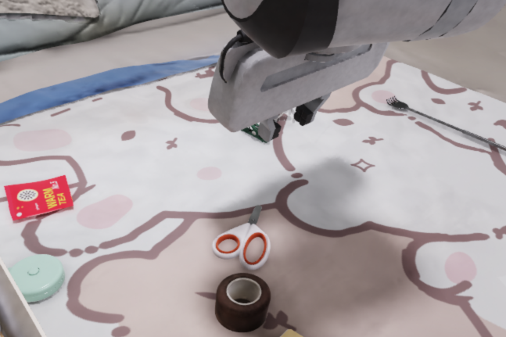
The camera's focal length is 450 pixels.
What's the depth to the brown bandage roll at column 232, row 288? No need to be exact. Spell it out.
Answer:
Thirty-nine centimetres
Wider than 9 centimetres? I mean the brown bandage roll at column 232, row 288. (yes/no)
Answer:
No
